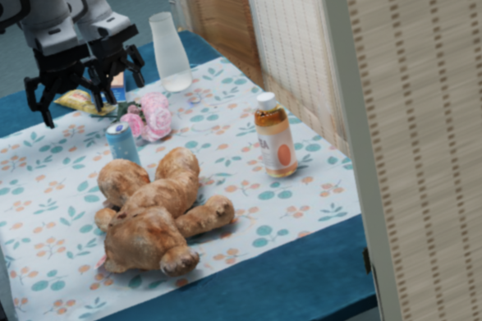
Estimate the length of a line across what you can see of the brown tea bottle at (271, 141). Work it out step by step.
True size: about 6.8 cm
Edges: (259, 144), (292, 137)
Apparent size = sqrt((292 - 259)^2 + (144 - 137)^2) = 34 px
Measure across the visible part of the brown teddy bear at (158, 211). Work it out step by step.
True size: about 28.6 cm
Edges: (96, 213), (234, 210)
Apparent size = sqrt((234 - 96)^2 + (213 - 210)^2) = 138 px
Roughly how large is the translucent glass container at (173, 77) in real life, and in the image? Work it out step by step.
True size: about 20.4 cm
Edges: (159, 12), (180, 90)
Apparent size = sqrt((180 - 159)^2 + (90 - 12)^2) = 81 px
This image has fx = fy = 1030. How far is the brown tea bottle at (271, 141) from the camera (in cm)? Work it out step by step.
Distance = focal length * true size / apparent size = 1030 * 6.8 / 34 = 206.0 cm
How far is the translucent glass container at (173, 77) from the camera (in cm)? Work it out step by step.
Distance = focal length * true size / apparent size = 1030 * 20.4 / 81 = 259.4 cm
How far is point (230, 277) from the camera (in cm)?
185.5
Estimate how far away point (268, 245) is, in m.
1.91
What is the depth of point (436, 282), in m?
1.69
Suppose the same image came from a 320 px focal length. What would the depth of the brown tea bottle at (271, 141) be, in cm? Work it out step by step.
Distance = focal length * true size / apparent size = 320 * 6.8 / 34 = 64.0 cm
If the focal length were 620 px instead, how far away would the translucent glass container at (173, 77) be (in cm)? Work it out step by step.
Distance = focal length * true size / apparent size = 620 * 20.4 / 81 = 156.1 cm
